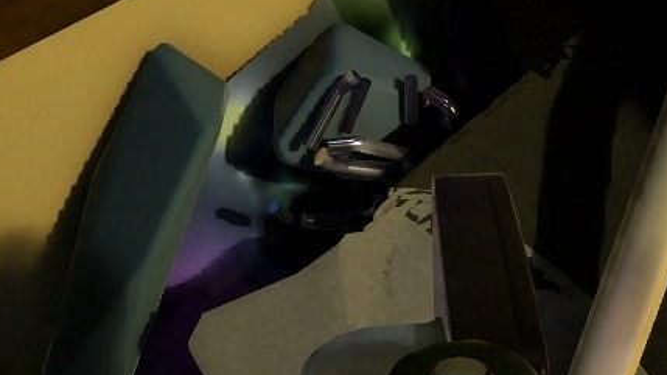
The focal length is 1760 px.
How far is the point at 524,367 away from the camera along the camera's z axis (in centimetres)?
12.6

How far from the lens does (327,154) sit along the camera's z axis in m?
0.33

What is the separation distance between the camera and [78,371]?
0.36 meters

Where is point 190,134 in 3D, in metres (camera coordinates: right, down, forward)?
(-0.028, -0.010, 0.346)

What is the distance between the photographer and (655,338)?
327mm

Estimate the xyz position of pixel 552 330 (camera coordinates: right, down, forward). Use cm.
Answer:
(4.1, 2.6, 32.6)

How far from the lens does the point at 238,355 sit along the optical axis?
0.33 meters

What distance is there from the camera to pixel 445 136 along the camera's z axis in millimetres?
359

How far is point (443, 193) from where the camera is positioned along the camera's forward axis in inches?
6.35

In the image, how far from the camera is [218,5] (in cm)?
36.1

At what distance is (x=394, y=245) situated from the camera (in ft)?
1.08
